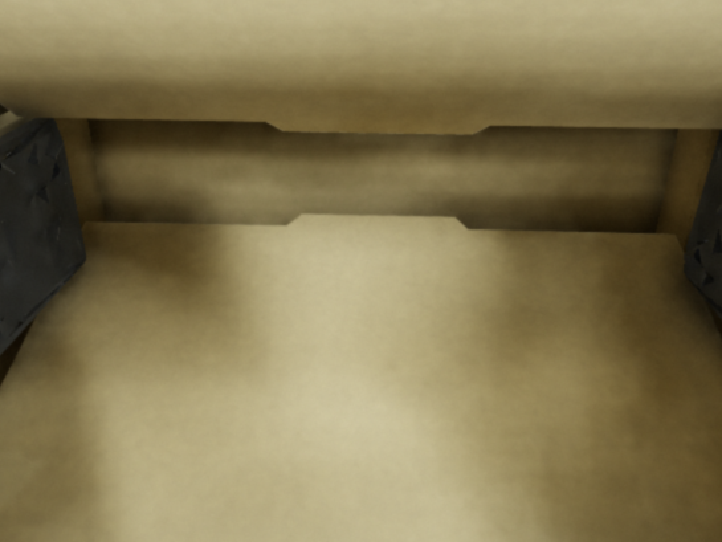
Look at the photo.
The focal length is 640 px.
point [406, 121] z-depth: 0.083 meters
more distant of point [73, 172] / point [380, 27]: point [73, 172]
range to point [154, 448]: 0.077 meters
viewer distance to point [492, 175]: 0.109 meters
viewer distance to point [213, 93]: 0.077 meters
